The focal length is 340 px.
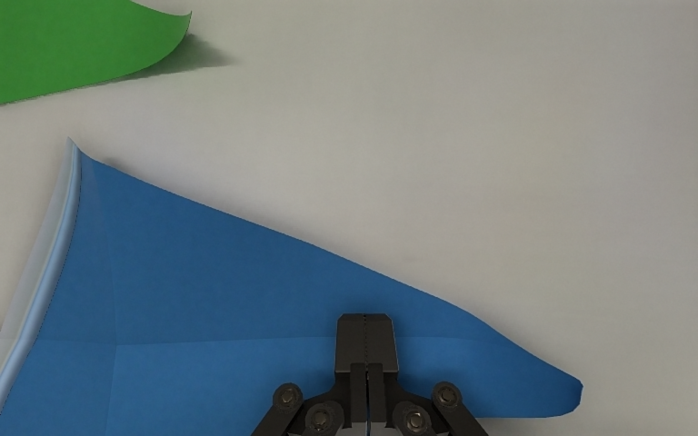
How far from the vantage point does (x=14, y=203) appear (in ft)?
0.395

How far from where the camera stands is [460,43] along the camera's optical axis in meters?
0.121

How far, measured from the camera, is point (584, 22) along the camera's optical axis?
121mm

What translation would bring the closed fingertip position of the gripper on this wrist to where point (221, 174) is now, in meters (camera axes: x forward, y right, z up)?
(0.006, -0.050, 0.045)

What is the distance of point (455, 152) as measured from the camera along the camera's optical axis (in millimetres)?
119

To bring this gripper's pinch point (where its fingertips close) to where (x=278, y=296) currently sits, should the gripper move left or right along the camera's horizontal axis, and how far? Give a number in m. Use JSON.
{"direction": "left", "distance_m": 0.028}

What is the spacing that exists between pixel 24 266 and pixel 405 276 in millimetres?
133

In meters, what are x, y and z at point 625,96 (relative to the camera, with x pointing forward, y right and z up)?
(0.119, 0.097, 0.043)

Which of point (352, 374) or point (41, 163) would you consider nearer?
point (352, 374)

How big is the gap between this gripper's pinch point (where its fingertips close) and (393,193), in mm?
40

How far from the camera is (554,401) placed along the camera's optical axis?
0.292 feet

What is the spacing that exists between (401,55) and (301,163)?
5.2 cm

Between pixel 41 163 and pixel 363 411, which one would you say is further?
pixel 41 163

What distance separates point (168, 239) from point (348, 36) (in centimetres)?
9.2

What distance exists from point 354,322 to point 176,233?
60 mm

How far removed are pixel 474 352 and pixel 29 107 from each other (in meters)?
0.177

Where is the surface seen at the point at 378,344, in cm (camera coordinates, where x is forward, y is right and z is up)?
(9.5, 0.8, -3.5)

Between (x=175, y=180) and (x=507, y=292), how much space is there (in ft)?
0.399

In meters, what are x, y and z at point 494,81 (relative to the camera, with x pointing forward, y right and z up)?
(0.120, 0.052, 0.048)

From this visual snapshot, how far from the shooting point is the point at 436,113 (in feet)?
0.394

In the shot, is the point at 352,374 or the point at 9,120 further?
the point at 9,120

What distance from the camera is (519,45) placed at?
12.1 cm

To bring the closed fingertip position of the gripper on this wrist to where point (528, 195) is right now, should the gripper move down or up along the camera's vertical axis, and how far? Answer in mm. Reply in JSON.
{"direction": "up", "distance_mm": 38}

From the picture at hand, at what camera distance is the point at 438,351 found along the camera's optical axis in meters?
0.114

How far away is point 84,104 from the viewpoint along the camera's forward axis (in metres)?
0.122
